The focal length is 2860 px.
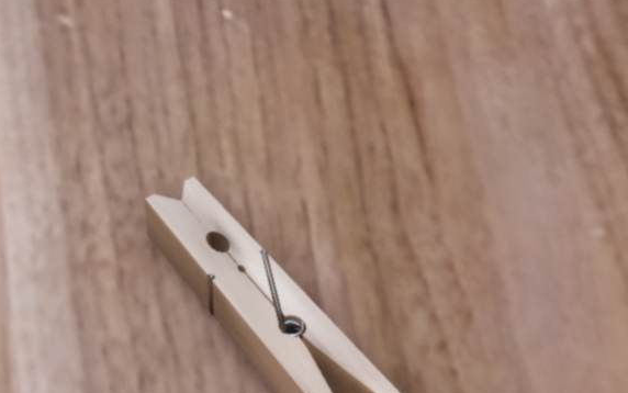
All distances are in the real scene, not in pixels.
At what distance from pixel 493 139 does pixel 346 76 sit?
0.109 feet

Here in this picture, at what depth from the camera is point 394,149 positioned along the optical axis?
1.776 feet

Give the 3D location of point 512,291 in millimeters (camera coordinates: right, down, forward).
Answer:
(36, 17, 515)

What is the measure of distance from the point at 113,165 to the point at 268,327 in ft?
0.20

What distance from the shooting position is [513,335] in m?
0.51

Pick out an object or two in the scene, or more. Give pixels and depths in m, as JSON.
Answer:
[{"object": "wooden clothespin", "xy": [305, 335], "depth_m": 0.495}]

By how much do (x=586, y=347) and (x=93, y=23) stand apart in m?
0.13

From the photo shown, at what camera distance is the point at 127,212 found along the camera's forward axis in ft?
1.74

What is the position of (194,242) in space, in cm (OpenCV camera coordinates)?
(-2.1, 0.8, 51.2)

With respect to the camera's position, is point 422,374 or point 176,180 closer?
point 422,374

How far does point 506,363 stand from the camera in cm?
50.3

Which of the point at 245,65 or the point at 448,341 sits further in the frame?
the point at 245,65

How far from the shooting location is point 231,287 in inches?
19.83

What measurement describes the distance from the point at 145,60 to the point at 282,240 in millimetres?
57

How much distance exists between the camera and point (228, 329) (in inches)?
19.96

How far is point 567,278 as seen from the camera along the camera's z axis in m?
0.52

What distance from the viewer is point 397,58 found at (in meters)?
0.56
